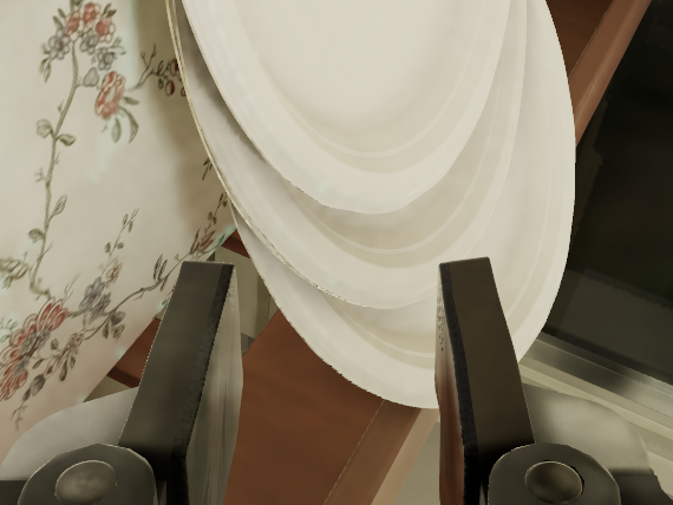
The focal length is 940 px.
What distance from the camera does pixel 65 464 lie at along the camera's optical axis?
0.089 metres

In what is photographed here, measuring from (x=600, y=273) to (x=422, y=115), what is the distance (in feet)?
2.649

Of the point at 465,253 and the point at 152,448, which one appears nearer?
the point at 152,448

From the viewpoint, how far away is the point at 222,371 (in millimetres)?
115

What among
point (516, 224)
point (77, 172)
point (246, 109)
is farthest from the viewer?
point (516, 224)

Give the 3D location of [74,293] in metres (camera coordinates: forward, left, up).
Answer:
(0.347, 0.095, -0.014)

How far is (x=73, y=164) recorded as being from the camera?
301 millimetres

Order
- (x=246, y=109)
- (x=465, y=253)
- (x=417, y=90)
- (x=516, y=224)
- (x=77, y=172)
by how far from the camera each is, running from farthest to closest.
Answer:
(x=516, y=224) → (x=465, y=253) → (x=417, y=90) → (x=77, y=172) → (x=246, y=109)

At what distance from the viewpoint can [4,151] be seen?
0.896ft

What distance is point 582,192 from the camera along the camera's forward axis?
3.536ft

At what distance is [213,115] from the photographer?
0.285 metres

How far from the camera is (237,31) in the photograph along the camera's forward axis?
0.253 metres

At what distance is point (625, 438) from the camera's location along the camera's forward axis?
0.097 metres

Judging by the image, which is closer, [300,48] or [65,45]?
[65,45]

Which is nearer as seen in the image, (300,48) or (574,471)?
(574,471)

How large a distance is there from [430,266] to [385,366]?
0.047 metres

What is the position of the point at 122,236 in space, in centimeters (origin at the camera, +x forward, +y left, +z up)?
(35.6, 8.0, 0.6)

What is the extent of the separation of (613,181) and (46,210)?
2.810 feet

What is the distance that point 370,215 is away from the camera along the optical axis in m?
0.386

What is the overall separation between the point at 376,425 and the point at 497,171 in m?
0.133

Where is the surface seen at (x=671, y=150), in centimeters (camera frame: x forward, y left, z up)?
(99.5, -35.9, 10.9)

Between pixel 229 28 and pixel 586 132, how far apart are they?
33.10 inches
